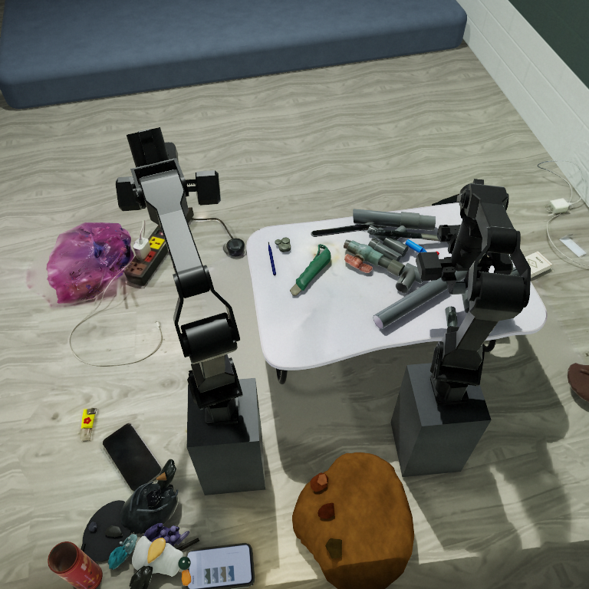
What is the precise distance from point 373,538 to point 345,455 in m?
0.184

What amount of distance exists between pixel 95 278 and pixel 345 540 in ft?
3.116

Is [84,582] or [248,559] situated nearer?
[84,582]

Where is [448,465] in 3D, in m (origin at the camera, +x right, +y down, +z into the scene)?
(0.352, 0.392, 1.334)

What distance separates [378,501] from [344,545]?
4.46 inches

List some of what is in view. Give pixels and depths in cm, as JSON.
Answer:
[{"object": "green utility knife", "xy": [325, 259], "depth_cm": 138.5}, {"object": "black phone", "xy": [126, 459], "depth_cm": 138.7}, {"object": "pink plastic bag", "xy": [76, 248], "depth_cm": 166.1}, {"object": "orange-brown lumpy toy", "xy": [347, 539], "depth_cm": 119.2}, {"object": "white charger", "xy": [555, 208], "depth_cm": 187.7}]

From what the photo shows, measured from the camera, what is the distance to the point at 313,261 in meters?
1.384

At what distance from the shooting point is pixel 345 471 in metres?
1.260

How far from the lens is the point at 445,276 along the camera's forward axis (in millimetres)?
1183

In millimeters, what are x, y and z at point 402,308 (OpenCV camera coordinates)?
(236, 31, 1279)

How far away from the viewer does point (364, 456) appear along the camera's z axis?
1.302 m

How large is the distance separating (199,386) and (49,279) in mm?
819

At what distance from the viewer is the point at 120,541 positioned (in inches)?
50.21

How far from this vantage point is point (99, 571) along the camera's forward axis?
4.002 ft

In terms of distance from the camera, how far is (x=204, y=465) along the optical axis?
119.9 centimetres

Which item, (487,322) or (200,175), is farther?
(200,175)

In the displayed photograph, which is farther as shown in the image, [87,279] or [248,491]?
[87,279]

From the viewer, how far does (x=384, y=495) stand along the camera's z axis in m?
1.237
